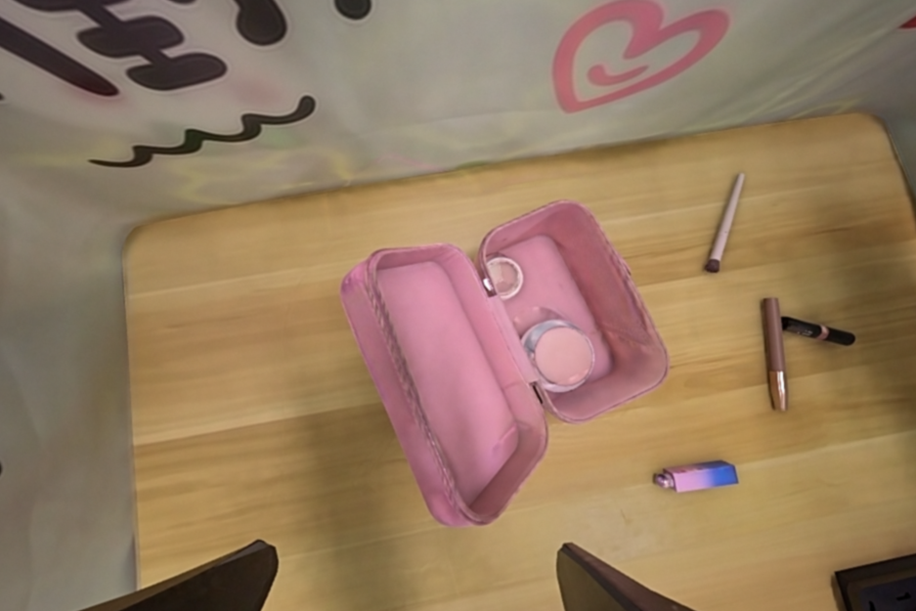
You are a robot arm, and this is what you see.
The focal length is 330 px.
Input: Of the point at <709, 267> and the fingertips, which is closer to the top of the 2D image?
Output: the point at <709, 267>
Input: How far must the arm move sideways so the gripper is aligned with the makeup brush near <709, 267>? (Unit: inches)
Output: right: 12.5 inches
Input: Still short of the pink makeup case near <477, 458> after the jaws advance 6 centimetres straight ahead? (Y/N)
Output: Y
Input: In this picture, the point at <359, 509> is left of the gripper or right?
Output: left
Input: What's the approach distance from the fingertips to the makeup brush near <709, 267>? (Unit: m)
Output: 0.313 metres
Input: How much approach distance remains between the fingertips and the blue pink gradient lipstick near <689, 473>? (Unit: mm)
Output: 207 millimetres
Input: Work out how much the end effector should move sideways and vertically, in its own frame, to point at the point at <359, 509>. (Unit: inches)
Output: left: 3.6 inches, down: 8.9 inches
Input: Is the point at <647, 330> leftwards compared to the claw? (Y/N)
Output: N
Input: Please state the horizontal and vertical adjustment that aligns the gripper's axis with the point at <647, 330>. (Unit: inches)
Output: right: 7.5 inches, down: 0.8 inches
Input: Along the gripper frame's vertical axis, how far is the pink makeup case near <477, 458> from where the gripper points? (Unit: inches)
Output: down: 3.7 inches
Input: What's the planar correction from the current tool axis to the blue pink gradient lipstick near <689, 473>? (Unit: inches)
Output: right: 10.3 inches, down: 7.3 inches
